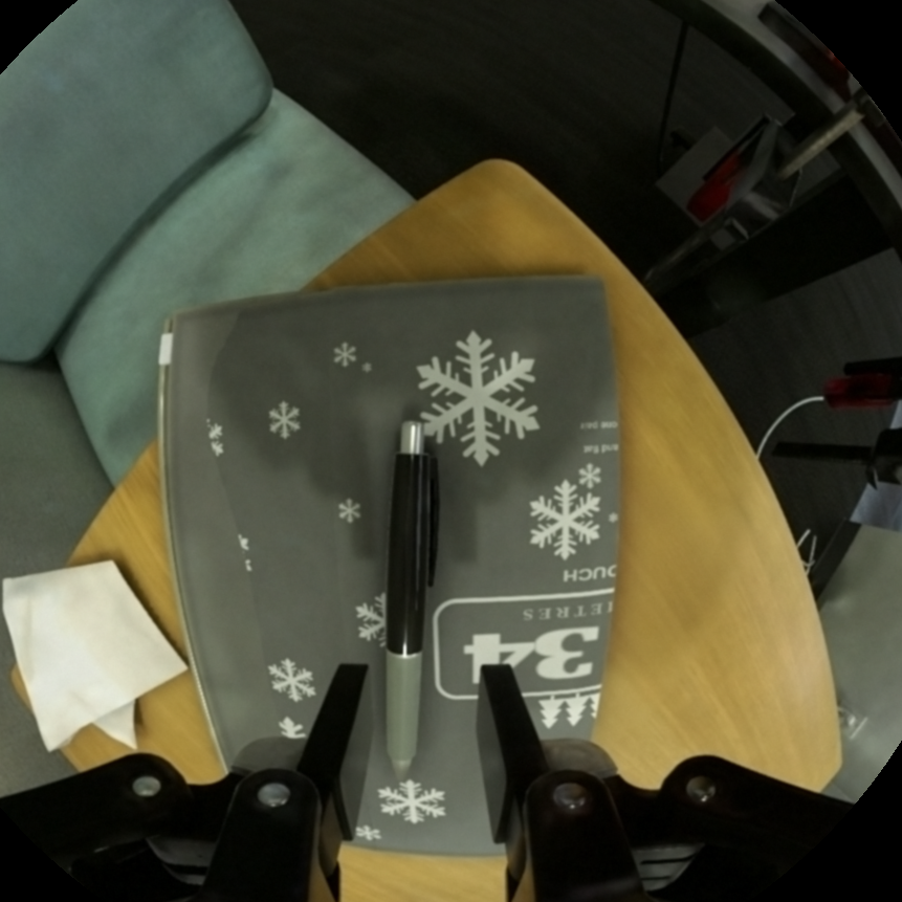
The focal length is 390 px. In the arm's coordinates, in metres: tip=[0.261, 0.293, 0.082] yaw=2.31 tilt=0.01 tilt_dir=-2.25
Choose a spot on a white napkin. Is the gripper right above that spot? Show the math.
White napkin: at (62, 666)
Spot straight below the gripper: (425, 629)
Gap right in the image ≈ -0.188 m
Gap up in the image ≈ -0.057 m
Image right, in the arm's axes = (cos(yaw), sin(yaw)) = (cos(2.31), sin(2.31)) = (-0.674, 0.739)
Image up, in the arm's axes = (-sin(yaw), cos(yaw)) = (-0.739, -0.674)
Move = gap right × image right + gap up × image up = -0.188 × (-0.674, 0.739) + (-0.057) × (-0.739, -0.674) = (0.169, -0.101) m
New position = tip + move = (0.261, 0.293) + (0.169, -0.101) = (0.430, 0.192) m
Distance to move = √(0.169² + (-0.101)²) = 0.197 m
Lined up (within 0.02 m)? 0.197 ≥ 0.02, so no
